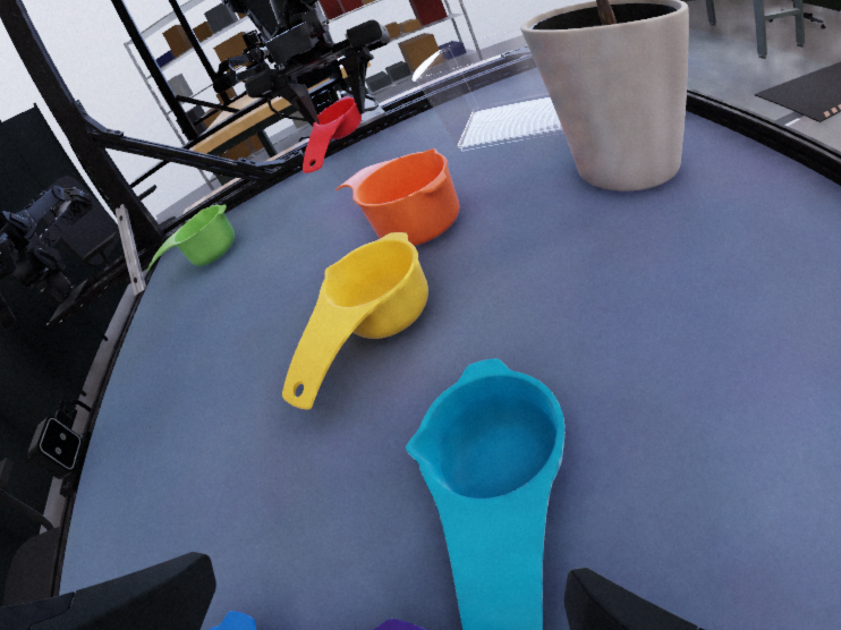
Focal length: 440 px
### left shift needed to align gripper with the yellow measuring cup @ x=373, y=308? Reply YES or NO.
YES

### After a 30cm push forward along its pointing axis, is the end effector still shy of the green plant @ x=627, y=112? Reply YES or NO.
NO

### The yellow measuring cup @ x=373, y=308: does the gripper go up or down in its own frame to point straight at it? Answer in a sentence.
In the gripper's own frame, the vertical direction toward the yellow measuring cup @ x=373, y=308 is up.

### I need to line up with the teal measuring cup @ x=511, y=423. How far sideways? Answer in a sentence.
The horizontal offset in the image from the tool tip to the teal measuring cup @ x=511, y=423 is 5.1cm right.

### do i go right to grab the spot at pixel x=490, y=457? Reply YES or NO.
YES

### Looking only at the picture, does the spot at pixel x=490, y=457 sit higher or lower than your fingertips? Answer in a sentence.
In the picture, the spot at pixel x=490, y=457 appears higher than the fingertips.

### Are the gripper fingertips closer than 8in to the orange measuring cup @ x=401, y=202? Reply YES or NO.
NO

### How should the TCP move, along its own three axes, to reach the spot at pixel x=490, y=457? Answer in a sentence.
The fingertips will meet the spot at pixel x=490, y=457 after a gripper-frame move of 3.9cm right, 1.5cm down and 12.6cm forward.

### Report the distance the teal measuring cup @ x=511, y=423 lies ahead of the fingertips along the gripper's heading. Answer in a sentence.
The remaining forward travel before the fingers are even with the teal measuring cup @ x=511, y=423 is 13.4cm.

